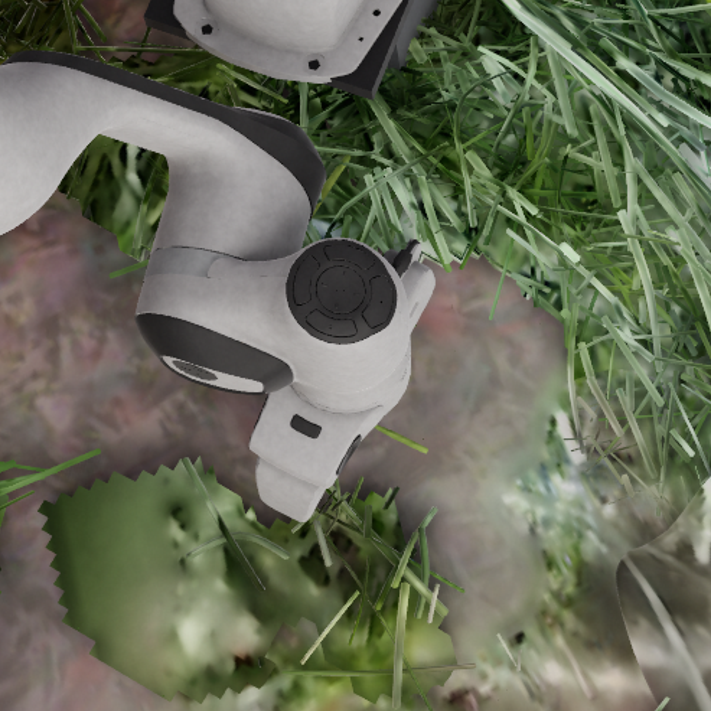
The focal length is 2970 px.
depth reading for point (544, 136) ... 2.18 metres.
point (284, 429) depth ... 2.01 metres.
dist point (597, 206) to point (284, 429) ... 0.33 metres.
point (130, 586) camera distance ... 2.13 metres.
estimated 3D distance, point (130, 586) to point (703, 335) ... 0.45 metres.
